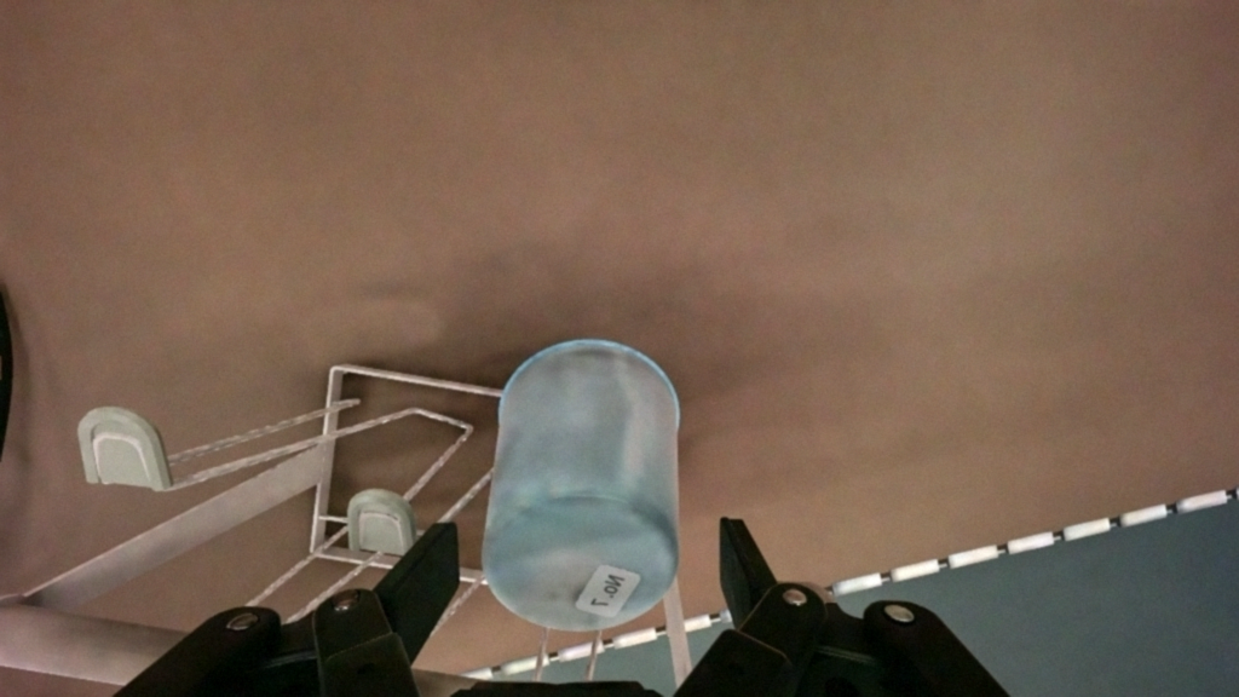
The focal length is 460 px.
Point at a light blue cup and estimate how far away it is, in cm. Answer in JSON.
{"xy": [618, 454], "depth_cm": 15.8}
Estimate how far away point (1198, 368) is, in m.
0.300
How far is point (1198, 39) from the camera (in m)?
0.284
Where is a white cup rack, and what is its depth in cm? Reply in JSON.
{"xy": [143, 455], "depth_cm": 13.6}
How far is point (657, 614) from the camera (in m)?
0.317
